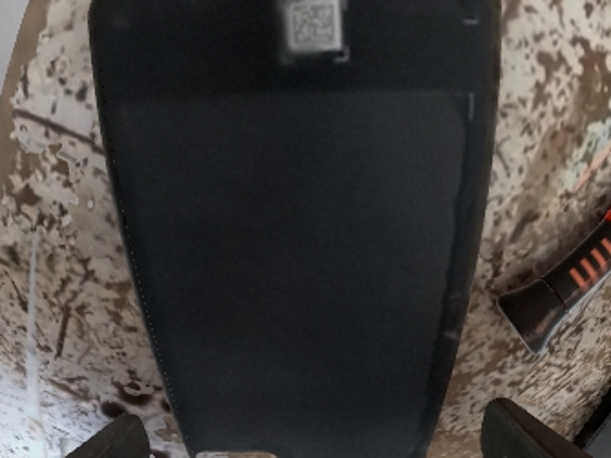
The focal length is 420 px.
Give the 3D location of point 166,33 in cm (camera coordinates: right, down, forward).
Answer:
(-2.3, -3.2, 6.1)

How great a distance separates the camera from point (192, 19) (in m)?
0.060

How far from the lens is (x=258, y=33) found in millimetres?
62

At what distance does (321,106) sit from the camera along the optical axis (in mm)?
68

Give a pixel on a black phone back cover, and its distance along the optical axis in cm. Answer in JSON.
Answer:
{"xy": [345, 99], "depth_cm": 6.8}

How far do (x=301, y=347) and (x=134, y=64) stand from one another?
0.067 m

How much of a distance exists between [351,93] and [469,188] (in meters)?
0.029

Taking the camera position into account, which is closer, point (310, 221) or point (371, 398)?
point (310, 221)

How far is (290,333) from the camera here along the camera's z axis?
88 mm

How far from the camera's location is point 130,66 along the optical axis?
2.46 inches

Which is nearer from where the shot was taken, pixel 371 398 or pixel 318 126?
pixel 318 126

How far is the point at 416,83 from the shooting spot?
0.067 m

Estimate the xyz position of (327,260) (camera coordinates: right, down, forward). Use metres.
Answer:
(0.004, 0.006, 0.081)

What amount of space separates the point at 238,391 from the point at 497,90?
0.087 metres

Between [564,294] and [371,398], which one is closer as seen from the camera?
[564,294]

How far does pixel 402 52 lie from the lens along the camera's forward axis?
64 mm

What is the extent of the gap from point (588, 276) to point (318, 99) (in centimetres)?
6.7

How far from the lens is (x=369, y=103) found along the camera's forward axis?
68 mm
